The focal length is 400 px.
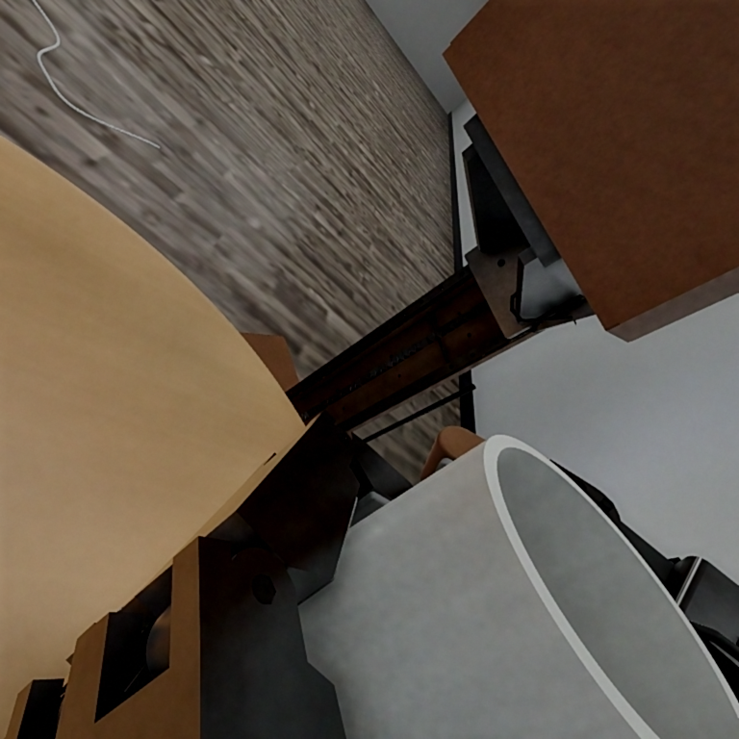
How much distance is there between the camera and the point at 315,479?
9.9cm

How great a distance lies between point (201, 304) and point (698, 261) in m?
0.415

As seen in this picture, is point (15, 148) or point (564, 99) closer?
point (564, 99)

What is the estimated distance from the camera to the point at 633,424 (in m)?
1.630

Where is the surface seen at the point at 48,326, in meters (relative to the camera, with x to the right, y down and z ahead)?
(-0.241, -0.032, 0.300)

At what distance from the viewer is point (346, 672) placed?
0.072 meters

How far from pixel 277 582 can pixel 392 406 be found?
64.5 centimetres

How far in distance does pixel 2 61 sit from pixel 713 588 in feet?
6.429

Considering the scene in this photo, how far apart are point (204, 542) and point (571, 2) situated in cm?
42.5

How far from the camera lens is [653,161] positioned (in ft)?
0.885

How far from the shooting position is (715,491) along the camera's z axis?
1.306 metres

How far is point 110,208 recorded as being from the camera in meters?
1.283

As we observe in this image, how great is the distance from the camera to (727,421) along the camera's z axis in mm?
1398

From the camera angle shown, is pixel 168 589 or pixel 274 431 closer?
pixel 168 589

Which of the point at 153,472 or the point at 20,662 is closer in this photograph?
the point at 20,662

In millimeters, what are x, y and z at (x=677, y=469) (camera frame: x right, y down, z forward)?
(1095, 353, 1422)

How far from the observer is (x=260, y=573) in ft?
0.220

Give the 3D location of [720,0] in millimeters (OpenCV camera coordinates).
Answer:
(218, -230, 249)

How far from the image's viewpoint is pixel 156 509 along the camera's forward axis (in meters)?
0.297

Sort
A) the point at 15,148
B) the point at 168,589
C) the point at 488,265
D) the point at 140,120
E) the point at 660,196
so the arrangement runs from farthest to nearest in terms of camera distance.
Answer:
the point at 140,120
the point at 488,265
the point at 15,148
the point at 660,196
the point at 168,589

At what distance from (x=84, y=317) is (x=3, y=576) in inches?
7.40

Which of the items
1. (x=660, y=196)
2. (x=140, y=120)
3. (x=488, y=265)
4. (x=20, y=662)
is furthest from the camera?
(x=140, y=120)

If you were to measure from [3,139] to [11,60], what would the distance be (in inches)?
57.71
